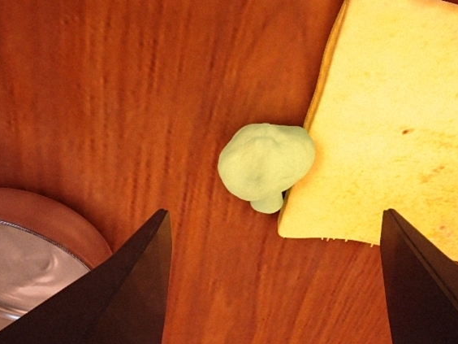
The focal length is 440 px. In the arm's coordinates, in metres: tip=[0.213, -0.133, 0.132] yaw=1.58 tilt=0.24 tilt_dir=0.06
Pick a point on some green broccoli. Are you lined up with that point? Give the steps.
Green broccoli: pixel (271, 162)
Going straight down, the gripper lands at: (272, 151)
Offset right in the image: about -0.001 m
Offset up in the image: about -0.003 m
Image right, in the arm's axes = (cos(yaw), sin(yaw)) = (cos(1.58), sin(1.58)) = (-0.009, 1.000)
Image up, in the arm's axes = (-sin(yaw), cos(yaw)) = (-1.000, -0.009)
Move = offset right * image right + offset up * image up = -0.001 * (-0.009, 1.000) + (-0.003) * (-1.000, -0.009) = (0.003, -0.001) m
Target = tip + move = (0.213, -0.133) + (0.003, -0.001) = (0.216, -0.134) m
Distance to move = sqrt(0.003^2 + (-0.001)^2) = 0.003 m
Lined up (within 0.02 m)? 0.003 < 0.02, so yes
